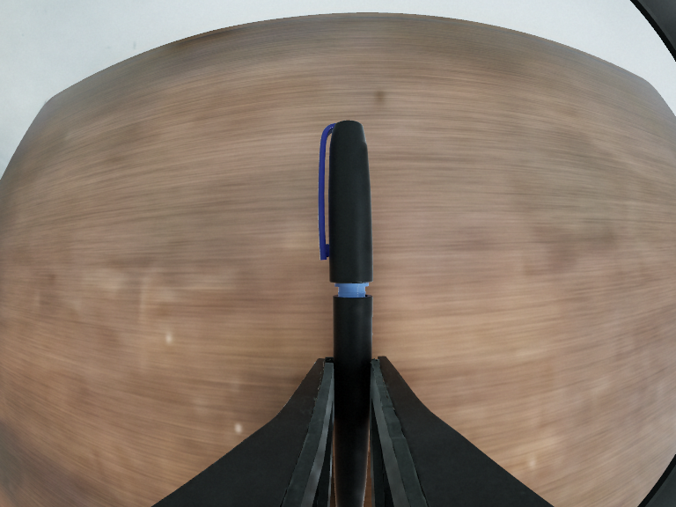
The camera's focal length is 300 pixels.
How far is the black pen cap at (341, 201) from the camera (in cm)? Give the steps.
True span ≈ 1.7 cm
Opposite edges: (317, 202), (371, 200)
Apparent span = √((371 - 317)² + (202 - 200)²) = 54 px
Depth = focal length × true span / apparent span = 300 × 1.7 / 54 = 9.4 cm
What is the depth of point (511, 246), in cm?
13.5
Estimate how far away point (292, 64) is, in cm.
20.0
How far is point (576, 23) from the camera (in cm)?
19.6
